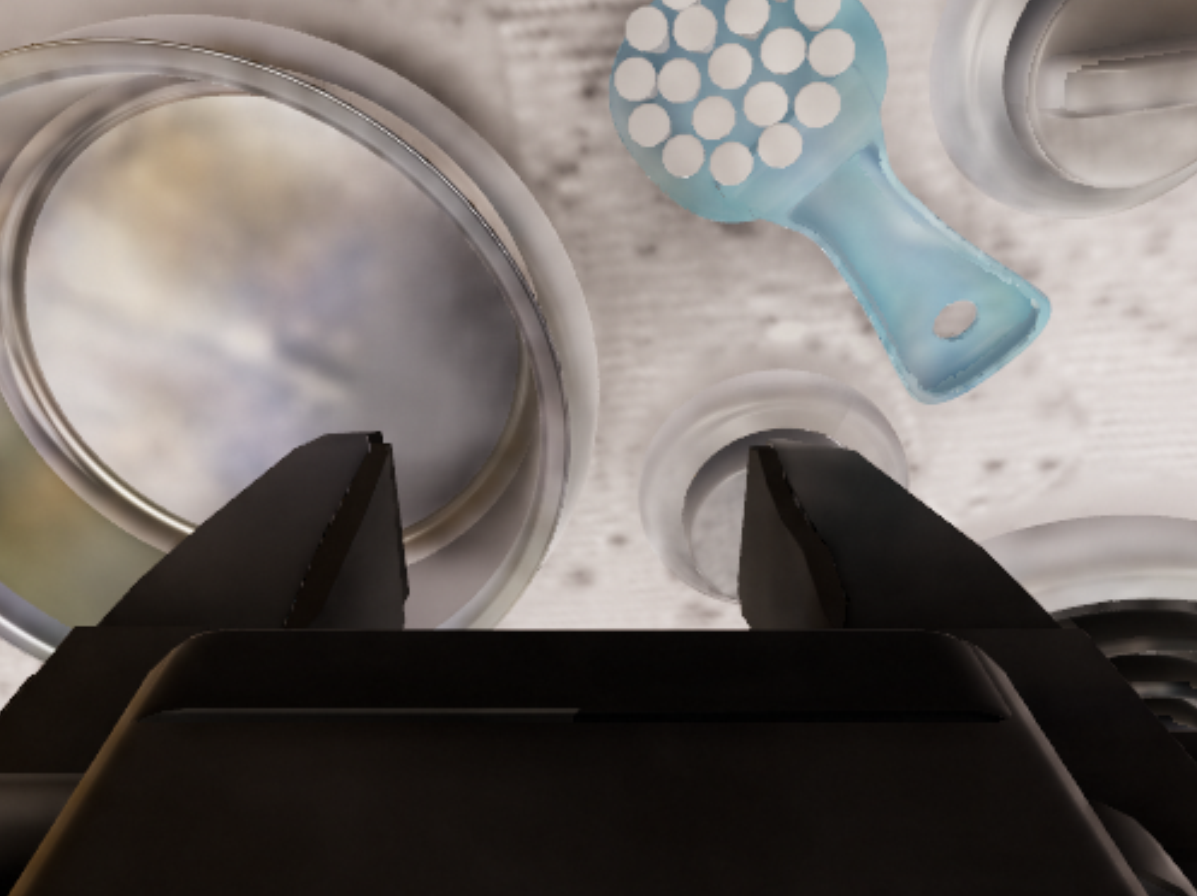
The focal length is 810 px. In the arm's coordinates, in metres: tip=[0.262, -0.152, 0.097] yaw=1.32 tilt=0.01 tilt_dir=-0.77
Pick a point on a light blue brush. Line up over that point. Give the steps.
Light blue brush: at (740, 63)
Going straight down, the gripper lands at: (575, 344)
Offset right in the picture ≈ 0.022 m
Offset up in the picture ≈ 0.048 m
Picture right, in the arm's axes = (cos(yaw), sin(yaw)) = (cos(1.32), sin(1.32)) = (0.248, 0.969)
Picture up, in the arm's axes = (-sin(yaw), cos(yaw)) = (-0.969, 0.248)
Move = offset right × picture right + offset up × picture up = 0.022 × (0.248, 0.969) + 0.048 × (-0.969, 0.248) = (-0.041, 0.033) m
New position = tip + move = (0.262, -0.152) + (-0.041, 0.033) = (0.221, -0.119) m
Distance to move = √((-0.041)² + 0.033²) = 0.053 m
Lined up before the move (within 0.02 m)? 0.053 ≥ 0.02, so no
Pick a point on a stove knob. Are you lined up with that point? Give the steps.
Stove knob: at (1190, 27)
Going straight down, the gripper lands at: (575, 344)
Offset right in the picture ≈ 0.089 m
Offset up in the picture ≈ 0.052 m
Picture right, in the arm's axes = (cos(yaw), sin(yaw)) = (cos(1.32), sin(1.32)) = (0.248, 0.969)
Picture up, in the arm's axes = (-sin(yaw), cos(yaw)) = (-0.969, 0.248)
Move = offset right × picture right + offset up × picture up = 0.089 × (0.248, 0.969) + 0.052 × (-0.969, 0.248) = (-0.028, 0.099) m
New position = tip + move = (0.262, -0.152) + (-0.028, 0.099) = (0.234, -0.053) m
Distance to move = √((-0.028)² + 0.099²) = 0.103 m
Lined up (within 0.02 m)? 0.103 ≥ 0.02, so no
